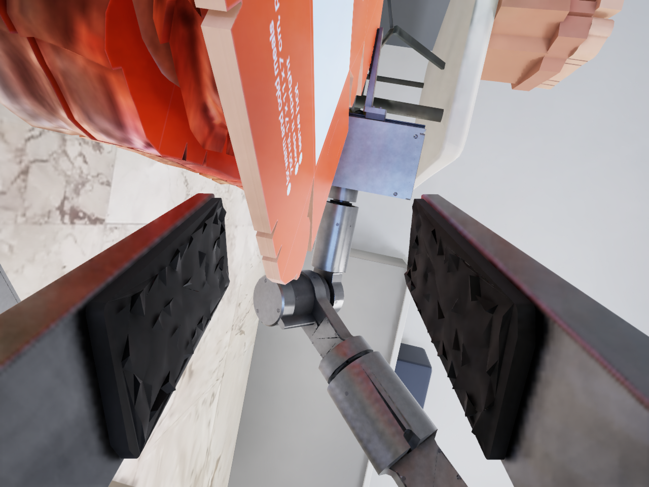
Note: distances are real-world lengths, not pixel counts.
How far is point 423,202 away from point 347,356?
340 millimetres

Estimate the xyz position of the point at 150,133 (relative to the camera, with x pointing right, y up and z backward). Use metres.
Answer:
(-0.074, 0.047, -0.164)

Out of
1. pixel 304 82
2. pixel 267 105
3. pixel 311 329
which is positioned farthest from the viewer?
pixel 311 329

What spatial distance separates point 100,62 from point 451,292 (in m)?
0.135

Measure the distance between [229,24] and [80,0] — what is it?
0.058 metres

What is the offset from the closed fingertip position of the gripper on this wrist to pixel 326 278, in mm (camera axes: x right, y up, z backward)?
(4, -44, -398)

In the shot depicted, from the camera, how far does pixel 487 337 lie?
48 millimetres

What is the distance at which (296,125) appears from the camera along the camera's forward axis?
0.586 feet

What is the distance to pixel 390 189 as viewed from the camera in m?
0.455

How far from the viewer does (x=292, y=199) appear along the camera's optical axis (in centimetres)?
20.1

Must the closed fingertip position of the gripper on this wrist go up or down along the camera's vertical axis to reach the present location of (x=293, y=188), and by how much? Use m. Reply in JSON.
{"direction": "up", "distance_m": 0.028}

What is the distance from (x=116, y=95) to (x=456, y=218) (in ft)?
0.439

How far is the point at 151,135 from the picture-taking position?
0.165 metres

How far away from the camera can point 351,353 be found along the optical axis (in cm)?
40.3

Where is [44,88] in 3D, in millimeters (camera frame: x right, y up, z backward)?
(-98, 54, -136)

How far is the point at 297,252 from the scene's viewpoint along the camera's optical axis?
0.247 meters

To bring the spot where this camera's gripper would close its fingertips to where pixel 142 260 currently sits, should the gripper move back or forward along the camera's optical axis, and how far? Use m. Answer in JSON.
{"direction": "back", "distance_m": 0.040}

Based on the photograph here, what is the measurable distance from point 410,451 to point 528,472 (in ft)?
1.250

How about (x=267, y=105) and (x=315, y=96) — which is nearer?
(x=267, y=105)

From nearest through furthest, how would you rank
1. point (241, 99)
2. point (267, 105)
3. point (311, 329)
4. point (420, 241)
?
point (420, 241) → point (241, 99) → point (267, 105) → point (311, 329)

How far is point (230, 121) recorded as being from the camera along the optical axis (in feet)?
0.402

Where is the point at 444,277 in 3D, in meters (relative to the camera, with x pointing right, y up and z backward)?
(0.020, -0.006, -0.065)

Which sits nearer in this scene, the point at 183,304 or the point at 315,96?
the point at 183,304

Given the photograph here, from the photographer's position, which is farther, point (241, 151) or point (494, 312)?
point (241, 151)

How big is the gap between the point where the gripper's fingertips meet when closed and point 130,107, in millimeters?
106

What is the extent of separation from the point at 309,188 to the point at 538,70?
2.765ft

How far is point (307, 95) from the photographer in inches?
7.36
